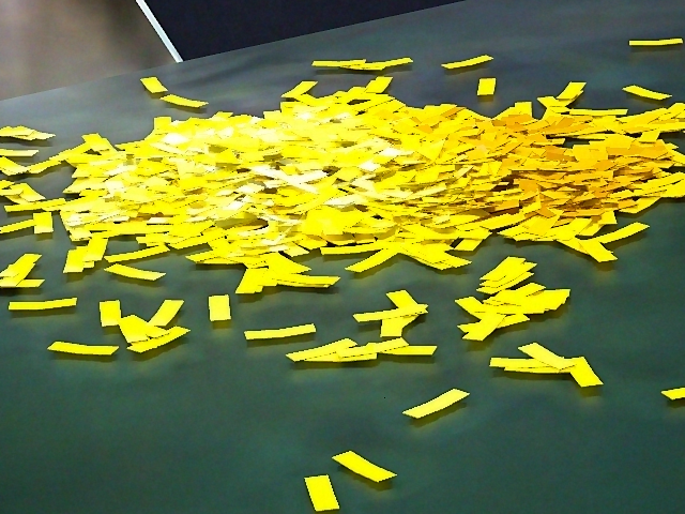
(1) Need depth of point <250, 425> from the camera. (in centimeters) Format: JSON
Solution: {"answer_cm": 51.1}
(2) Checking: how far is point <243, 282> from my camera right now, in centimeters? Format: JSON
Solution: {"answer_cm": 57.9}
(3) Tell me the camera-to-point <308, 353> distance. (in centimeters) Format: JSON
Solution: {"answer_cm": 53.9}
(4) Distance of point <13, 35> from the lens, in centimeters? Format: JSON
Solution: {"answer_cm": 73.2}
